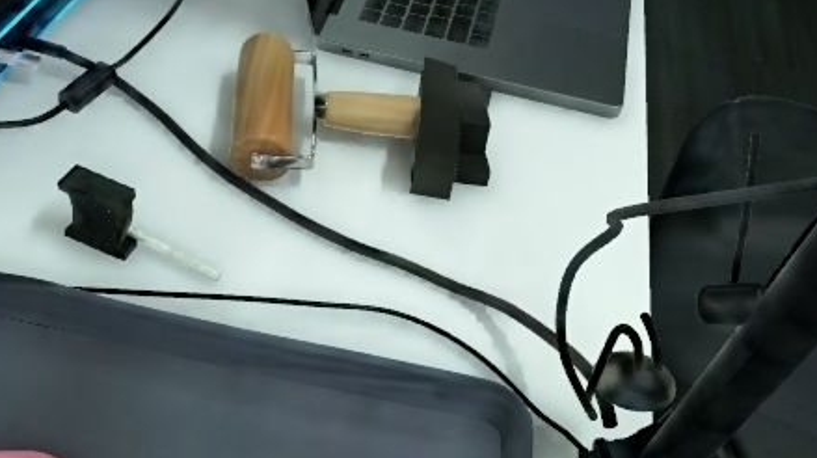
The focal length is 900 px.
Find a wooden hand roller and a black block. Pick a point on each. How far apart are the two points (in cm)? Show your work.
Wooden hand roller: at (438, 144), depth ≈ 60.4 cm
Black block: at (93, 196), depth ≈ 52.8 cm
Offset in the image plane ≈ 21.4 cm
Depth offset = 60.4 − 52.8 = 7.6 cm
Distance = √(offset in the image plane² + depth offset²) = √(21.4² + 7.6²) = 22.7 cm
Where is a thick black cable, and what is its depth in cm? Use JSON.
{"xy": [220, 172], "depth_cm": 61.0}
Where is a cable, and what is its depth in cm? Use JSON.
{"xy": [596, 244], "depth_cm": 33.8}
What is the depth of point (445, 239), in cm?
60.1
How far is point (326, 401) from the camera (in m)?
0.501
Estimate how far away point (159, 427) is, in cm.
47.8
